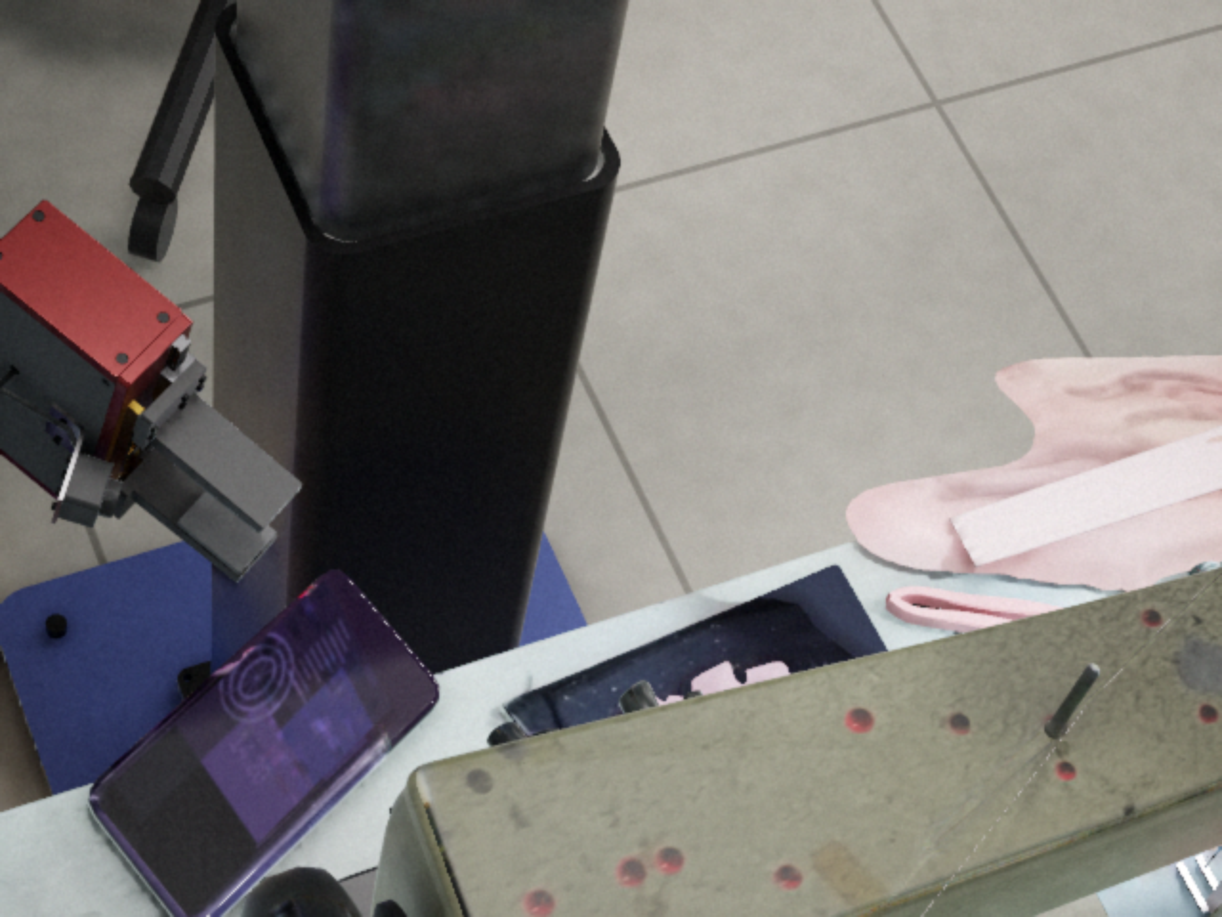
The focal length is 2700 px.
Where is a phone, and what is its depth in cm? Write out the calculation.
Location: (316, 742)
Edge pixels: (135, 869), (395, 632)
Apparent size = sqrt((395 - 135)^2 + (869 - 632)^2) = 352 px
Actual size: about 15.6 cm
Depth = focal length * actual size / apparent size = 2700 * 15.6 / 352 = 119.7 cm
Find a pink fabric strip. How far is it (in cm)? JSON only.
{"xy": [1104, 499], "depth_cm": 127.1}
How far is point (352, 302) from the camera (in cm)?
132.7
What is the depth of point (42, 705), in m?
1.972
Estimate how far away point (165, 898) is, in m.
1.119
